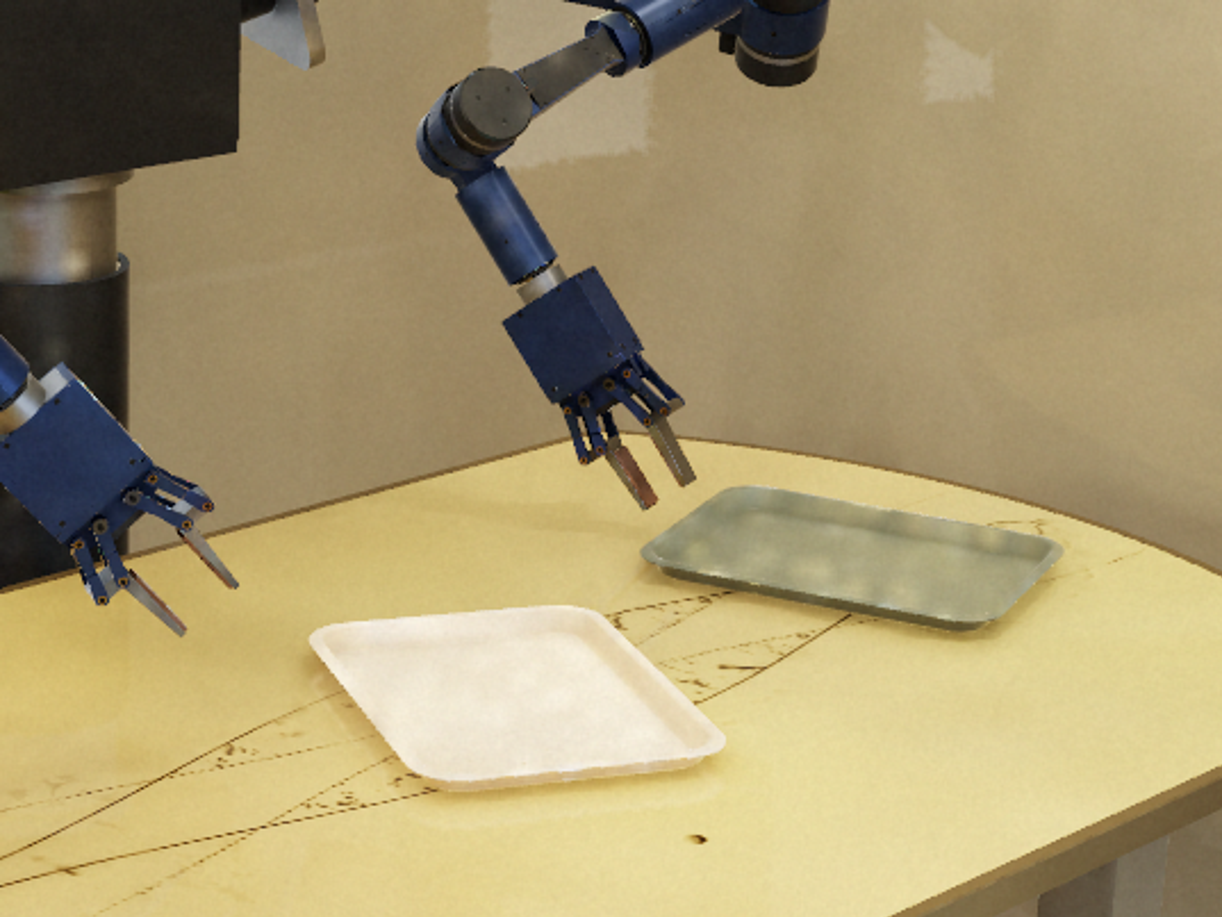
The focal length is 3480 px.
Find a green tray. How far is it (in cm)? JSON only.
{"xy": [970, 592], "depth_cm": 278.3}
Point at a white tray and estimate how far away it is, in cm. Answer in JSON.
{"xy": [556, 667], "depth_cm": 257.4}
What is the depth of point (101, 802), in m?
2.300
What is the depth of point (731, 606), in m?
2.727
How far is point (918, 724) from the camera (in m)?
2.514
